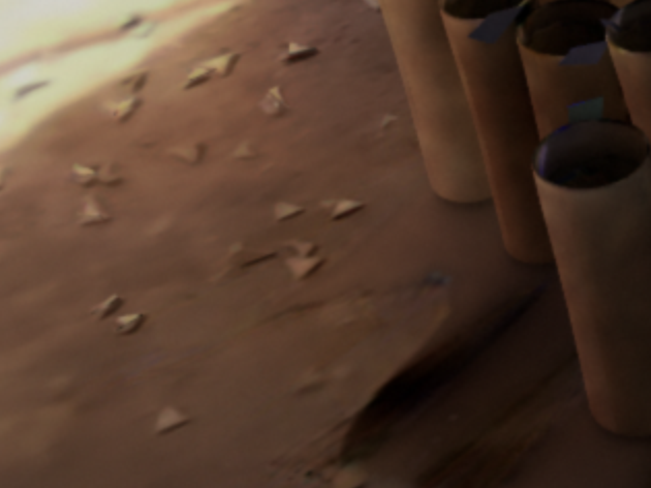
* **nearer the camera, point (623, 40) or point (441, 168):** point (623, 40)
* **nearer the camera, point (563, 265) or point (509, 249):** point (563, 265)
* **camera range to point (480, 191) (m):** 3.1
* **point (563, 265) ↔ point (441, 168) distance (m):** 0.5
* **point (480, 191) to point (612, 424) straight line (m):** 0.5
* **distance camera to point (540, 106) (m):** 2.8
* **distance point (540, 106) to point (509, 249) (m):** 0.3
